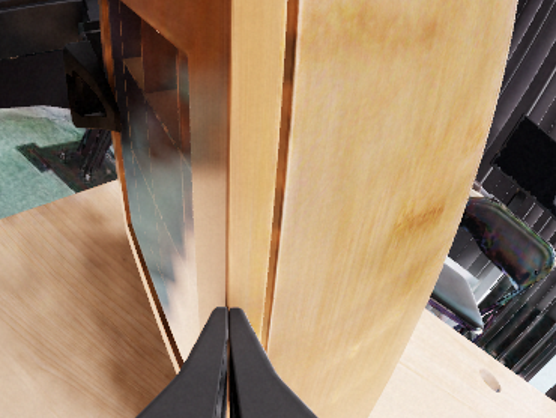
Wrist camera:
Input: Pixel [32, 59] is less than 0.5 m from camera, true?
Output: no
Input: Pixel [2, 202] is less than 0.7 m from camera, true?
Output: no
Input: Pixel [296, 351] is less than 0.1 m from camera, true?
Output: no
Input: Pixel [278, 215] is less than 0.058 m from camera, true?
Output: no
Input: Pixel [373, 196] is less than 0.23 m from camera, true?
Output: yes
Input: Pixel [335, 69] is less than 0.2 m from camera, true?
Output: yes
